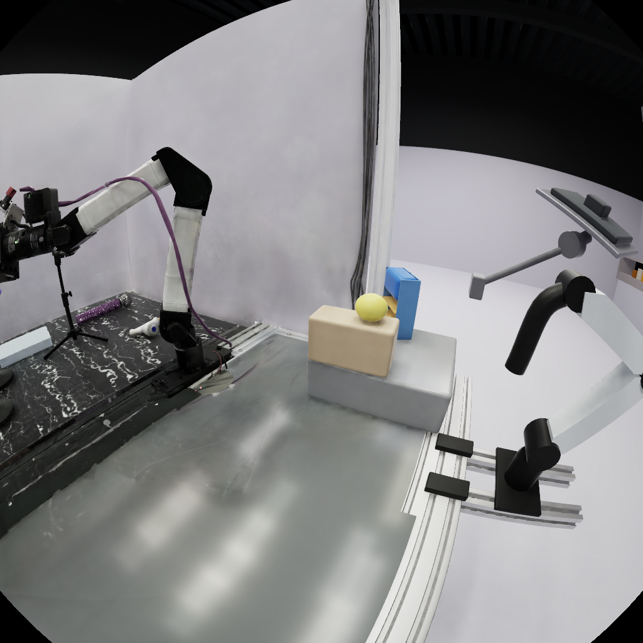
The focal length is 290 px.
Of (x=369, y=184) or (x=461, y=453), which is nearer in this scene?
(x=461, y=453)

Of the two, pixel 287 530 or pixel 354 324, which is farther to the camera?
pixel 354 324

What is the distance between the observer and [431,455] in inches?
15.87

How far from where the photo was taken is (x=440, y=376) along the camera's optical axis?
0.456 metres

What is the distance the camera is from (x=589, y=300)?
207 mm

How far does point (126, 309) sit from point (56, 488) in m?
0.781

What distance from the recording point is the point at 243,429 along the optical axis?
1.451ft

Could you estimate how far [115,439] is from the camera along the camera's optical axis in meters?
0.370

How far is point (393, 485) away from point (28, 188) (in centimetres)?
84.3

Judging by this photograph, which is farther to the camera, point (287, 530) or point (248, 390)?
point (248, 390)

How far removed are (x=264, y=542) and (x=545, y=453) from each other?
0.369 metres

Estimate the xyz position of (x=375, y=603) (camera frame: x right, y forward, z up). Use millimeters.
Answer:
(57, 195, -294)

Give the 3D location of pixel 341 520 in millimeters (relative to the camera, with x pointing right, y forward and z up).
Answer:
(25, 299, -247)

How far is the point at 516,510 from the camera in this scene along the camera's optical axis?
27.6 cm

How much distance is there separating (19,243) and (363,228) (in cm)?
69.7

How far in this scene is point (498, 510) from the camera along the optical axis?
289 mm

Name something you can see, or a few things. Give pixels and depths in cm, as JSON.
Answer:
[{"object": "yellow toy lemon", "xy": [373, 312], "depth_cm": 42.6}, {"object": "plastic compartment box", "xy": [23, 348], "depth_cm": 52.3}, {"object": "gray box", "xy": [411, 372], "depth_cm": 46.6}, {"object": "beige box", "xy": [341, 341], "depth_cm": 45.3}]

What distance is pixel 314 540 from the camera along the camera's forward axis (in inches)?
10.69
